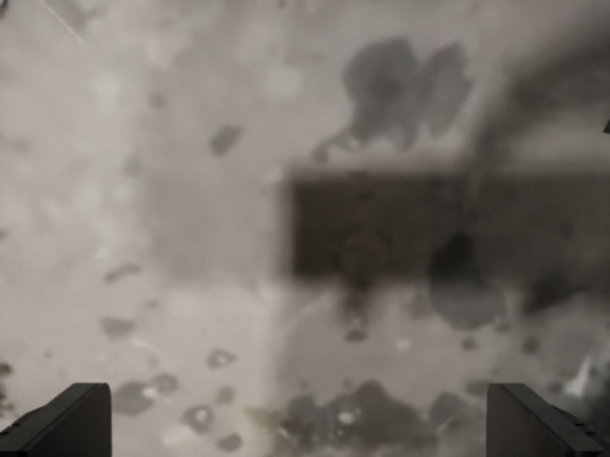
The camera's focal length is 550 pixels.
Find out if pixel (57,194) is farther than 62 cm from the camera -> no
Determine whether pixel (487,29) or pixel (522,324) is closer to the camera. -> pixel (487,29)
Nearer to camera: pixel (561,164), or pixel (236,441)? -> pixel (561,164)
If I'm looking through this camera, how far away is pixel (498,198)? Give it in cm. Number only. -> 29.3
How far off is pixel (329,415) from whoever took this picture? Give it in cm. Number only. -> 33.0
Length of the straight line joining pixel (487,29) and pixel (329,415)? Give it in cm. Number only. -> 23.2
